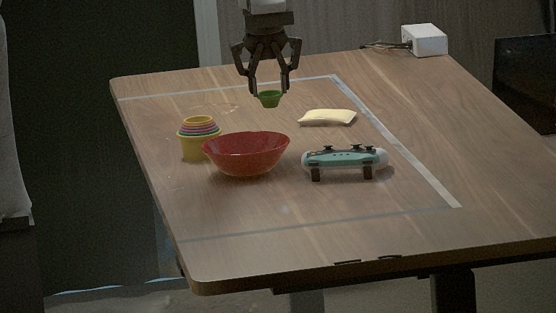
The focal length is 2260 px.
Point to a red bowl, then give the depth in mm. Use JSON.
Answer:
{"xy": [236, 160], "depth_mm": 4084}

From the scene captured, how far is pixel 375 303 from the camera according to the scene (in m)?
6.101

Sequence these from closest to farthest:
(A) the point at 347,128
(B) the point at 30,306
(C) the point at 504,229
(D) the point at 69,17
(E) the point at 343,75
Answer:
(C) the point at 504,229 < (B) the point at 30,306 < (A) the point at 347,128 < (E) the point at 343,75 < (D) the point at 69,17

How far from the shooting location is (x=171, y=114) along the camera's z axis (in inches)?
181.93

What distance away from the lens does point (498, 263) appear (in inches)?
145.16

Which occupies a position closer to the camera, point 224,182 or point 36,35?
point 224,182

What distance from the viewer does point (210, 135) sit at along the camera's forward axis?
4.243 m

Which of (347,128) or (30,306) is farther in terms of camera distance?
(347,128)

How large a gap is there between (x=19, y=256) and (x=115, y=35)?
7.215 feet

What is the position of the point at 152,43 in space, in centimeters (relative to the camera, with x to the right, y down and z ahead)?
(-34.0, -30.7, 612.9)

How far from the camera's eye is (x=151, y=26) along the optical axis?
6117 mm

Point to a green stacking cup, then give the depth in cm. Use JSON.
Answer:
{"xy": [267, 98], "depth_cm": 421.3}

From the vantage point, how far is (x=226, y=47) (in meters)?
6.143

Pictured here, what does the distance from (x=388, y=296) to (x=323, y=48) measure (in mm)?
699

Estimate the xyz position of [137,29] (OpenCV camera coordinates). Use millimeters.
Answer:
(-381, -344, 6120)

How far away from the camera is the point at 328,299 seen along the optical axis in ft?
20.212

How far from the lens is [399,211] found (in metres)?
3.850

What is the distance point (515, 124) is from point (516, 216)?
0.586 m

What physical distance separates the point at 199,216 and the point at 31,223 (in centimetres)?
30.0
